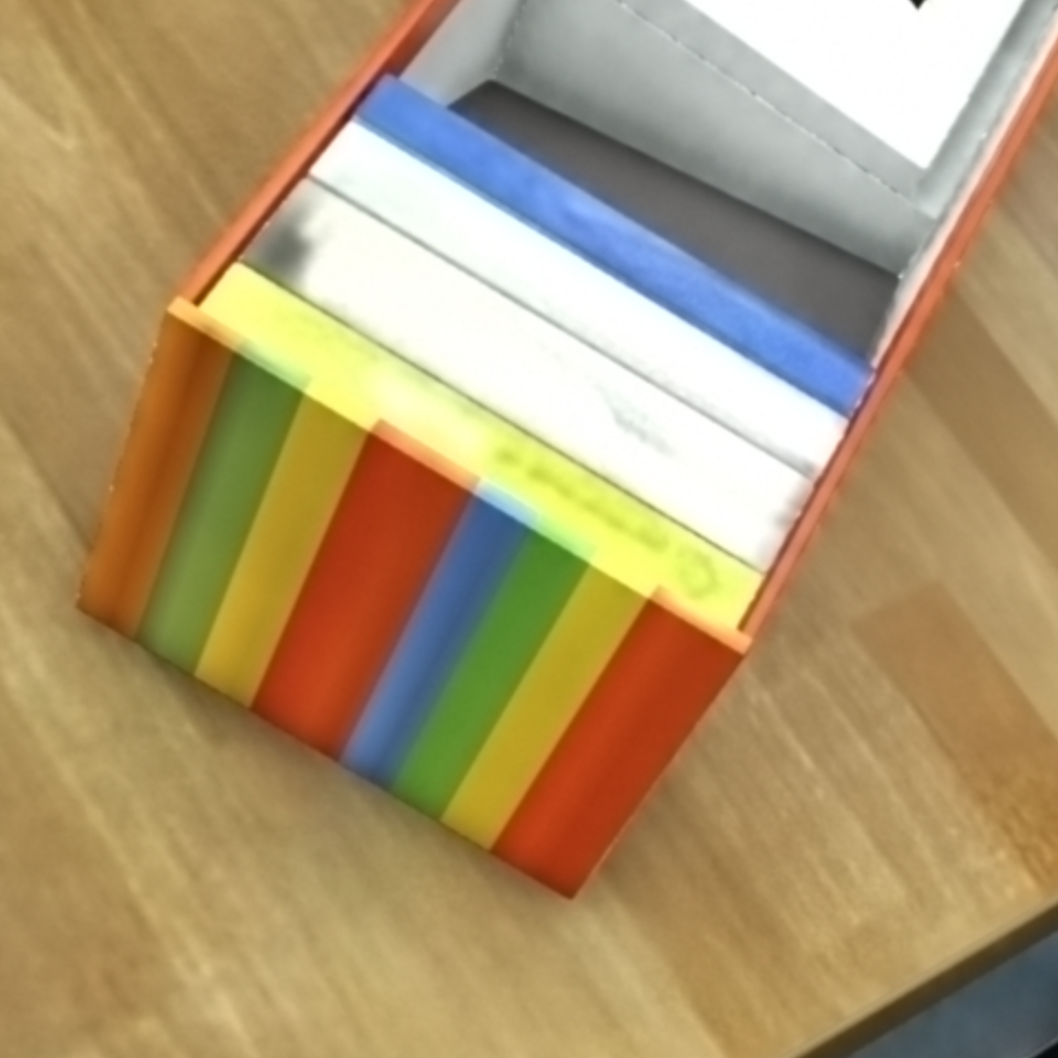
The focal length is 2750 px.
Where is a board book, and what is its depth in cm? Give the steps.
Location: (307, 245)
Opposite edges: (269, 218), (790, 531)
Span in the image = √((790 - 269)² + (531 - 218)²) = 608 px
Actual span ≈ 10.0 cm
Distance from the camera = focal length × actual span / span in the image = 2750 × 10.0 / 608 = 45.2 cm
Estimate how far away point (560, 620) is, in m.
0.45
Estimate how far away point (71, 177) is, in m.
0.56
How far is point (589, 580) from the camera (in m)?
0.44
